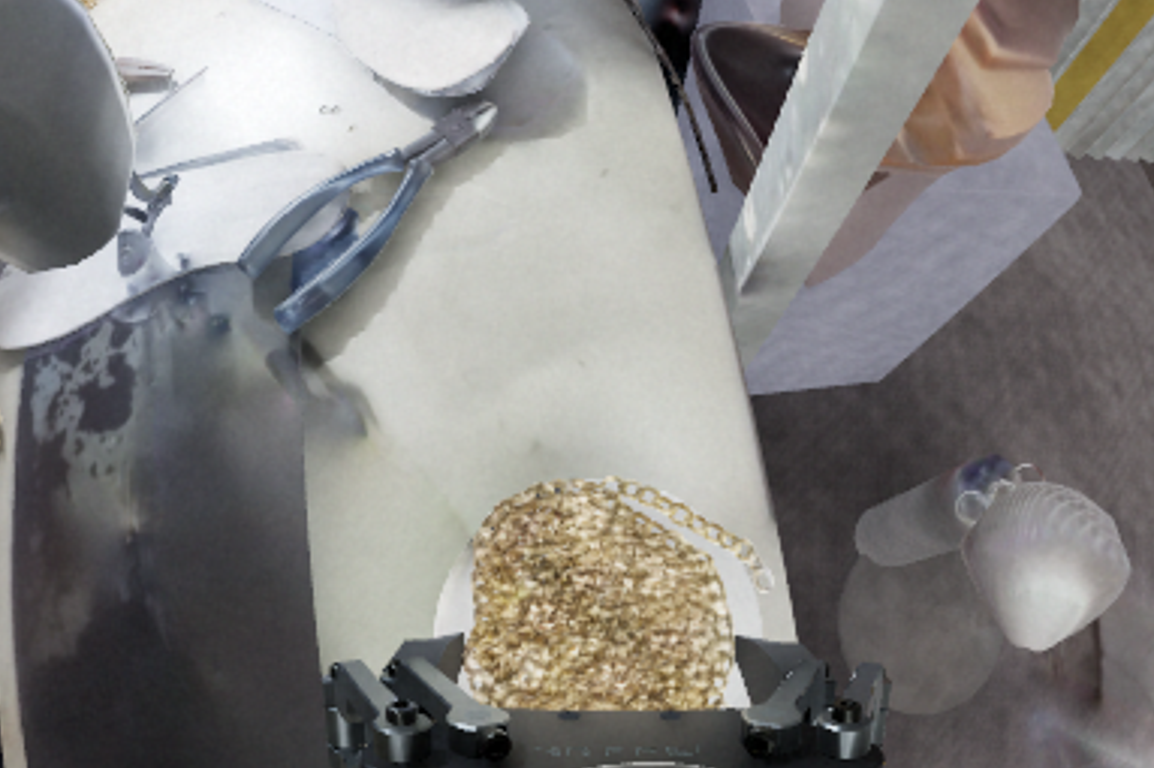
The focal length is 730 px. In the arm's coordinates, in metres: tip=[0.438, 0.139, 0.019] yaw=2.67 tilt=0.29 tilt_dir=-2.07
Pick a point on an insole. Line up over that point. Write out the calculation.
Insole: pixel (444, 46)
Spot straight below the gripper: (591, 639)
Offset right in the image: about -0.086 m
Offset up in the image: about 0.316 m
Image right, in the arm's axes = (cos(yaw), sin(yaw)) = (cos(2.67), sin(2.67)) = (-0.891, 0.454)
Image up, in the arm's axes = (-sin(yaw), cos(yaw)) = (-0.454, -0.891)
Move = offset right * image right + offset up * image up = -0.086 * (-0.891, 0.454) + 0.316 * (-0.454, -0.891) = (-0.067, -0.321) m
Target = tip + move = (0.438, 0.139) + (-0.067, -0.321) = (0.371, -0.182) m
Length of the move = sqrt((-0.067)^2 + (-0.321)^2) = 0.328 m
Lined up to begin with (within 0.02 m)? 0.328 >= 0.02, so no
